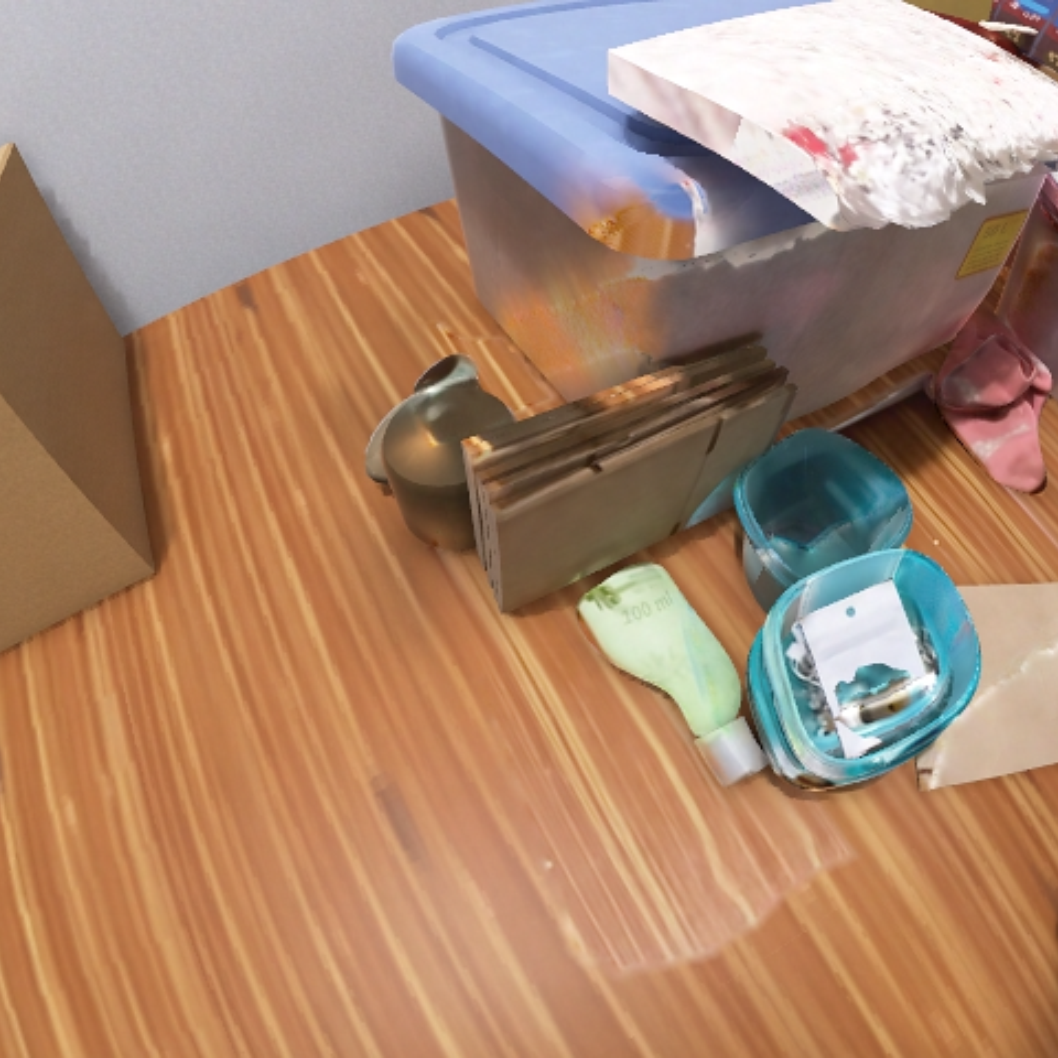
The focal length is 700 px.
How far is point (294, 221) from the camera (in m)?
0.708
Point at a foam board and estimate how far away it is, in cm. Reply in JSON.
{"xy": [891, 115], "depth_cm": 22.3}
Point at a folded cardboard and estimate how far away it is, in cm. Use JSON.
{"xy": [677, 433], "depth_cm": 36.7}
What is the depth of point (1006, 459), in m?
0.494
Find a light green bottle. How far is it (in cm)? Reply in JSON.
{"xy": [613, 618], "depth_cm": 43.4}
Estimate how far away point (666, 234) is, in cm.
29.2
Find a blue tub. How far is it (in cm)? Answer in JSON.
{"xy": [948, 618], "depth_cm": 34.0}
